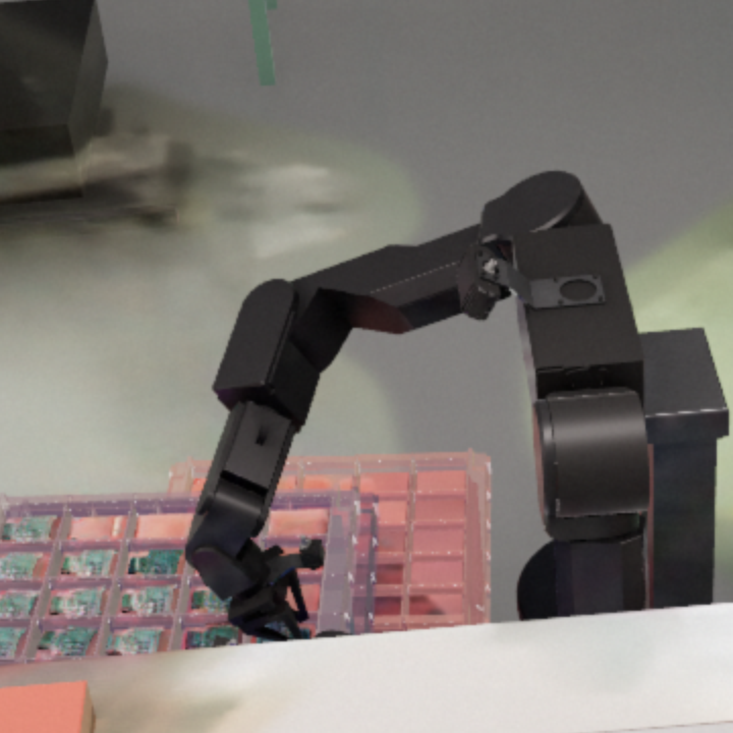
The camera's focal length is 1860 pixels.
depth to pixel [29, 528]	2.5 metres
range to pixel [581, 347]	1.9 metres
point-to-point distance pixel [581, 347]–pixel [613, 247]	0.2 metres
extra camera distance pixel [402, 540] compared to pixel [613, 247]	0.9 metres
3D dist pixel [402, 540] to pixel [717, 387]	1.0 metres
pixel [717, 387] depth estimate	2.0 metres
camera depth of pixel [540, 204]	2.1 metres
